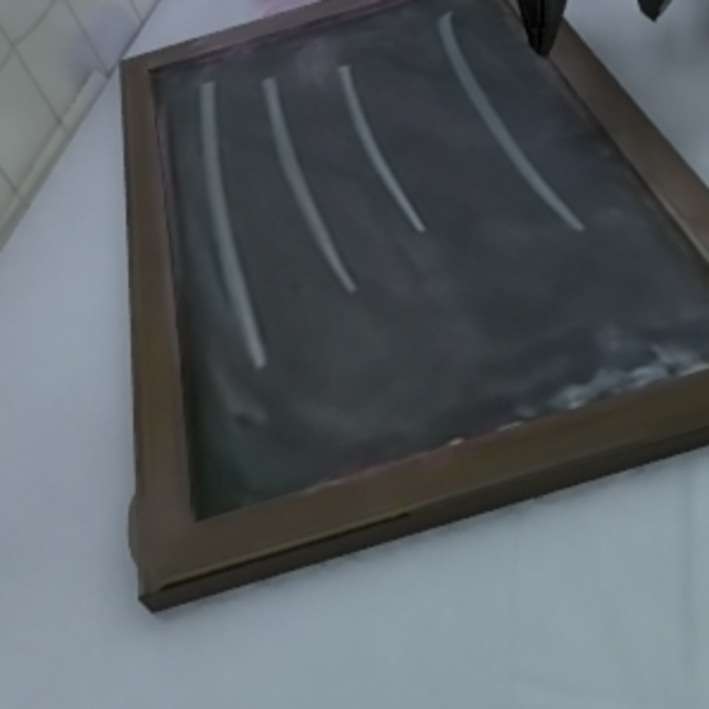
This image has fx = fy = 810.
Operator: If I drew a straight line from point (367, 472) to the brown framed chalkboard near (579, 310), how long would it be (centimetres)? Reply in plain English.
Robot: Just about 12.1 cm.
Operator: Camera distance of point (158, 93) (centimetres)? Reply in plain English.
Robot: Its depth is about 53.3 cm.
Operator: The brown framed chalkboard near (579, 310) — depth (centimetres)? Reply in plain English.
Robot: Roughly 36.5 cm.
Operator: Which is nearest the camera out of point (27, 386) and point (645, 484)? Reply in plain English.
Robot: Point (645, 484), it seems.
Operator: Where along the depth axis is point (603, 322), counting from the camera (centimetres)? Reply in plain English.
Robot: It's roughly 35.9 cm from the lens.
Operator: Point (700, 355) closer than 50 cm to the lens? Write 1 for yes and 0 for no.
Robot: 1
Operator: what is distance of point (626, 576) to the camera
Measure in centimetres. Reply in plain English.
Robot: Maybe 30.7 cm.
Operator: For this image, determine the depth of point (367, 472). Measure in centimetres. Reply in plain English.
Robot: Around 33.1 cm.
